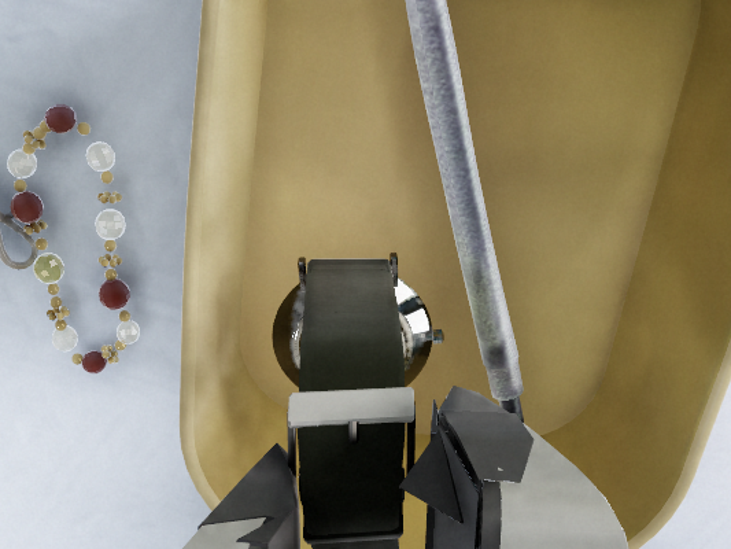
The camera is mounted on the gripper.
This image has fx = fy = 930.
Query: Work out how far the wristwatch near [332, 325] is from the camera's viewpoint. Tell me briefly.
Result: Approximately 17.5cm.
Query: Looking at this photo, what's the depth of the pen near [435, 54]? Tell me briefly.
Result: Depth: 22.0cm.
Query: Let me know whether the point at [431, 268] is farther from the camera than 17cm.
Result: Yep
